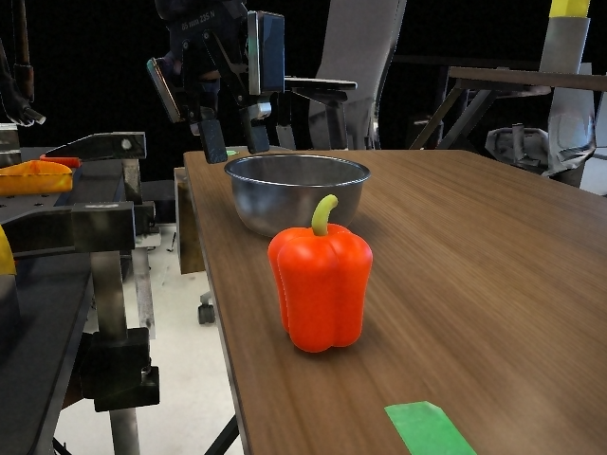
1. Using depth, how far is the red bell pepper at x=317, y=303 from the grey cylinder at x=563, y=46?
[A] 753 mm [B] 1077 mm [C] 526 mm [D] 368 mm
[C] 526 mm
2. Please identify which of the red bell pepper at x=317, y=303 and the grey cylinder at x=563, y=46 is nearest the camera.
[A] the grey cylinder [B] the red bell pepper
[B] the red bell pepper
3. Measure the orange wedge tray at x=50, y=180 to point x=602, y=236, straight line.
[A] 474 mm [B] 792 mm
[A] 474 mm
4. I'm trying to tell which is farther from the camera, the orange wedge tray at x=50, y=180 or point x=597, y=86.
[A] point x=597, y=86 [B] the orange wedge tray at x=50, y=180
[A] point x=597, y=86
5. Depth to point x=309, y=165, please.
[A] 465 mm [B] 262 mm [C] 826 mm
[A] 465 mm
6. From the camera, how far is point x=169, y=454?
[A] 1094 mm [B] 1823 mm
[A] 1094 mm
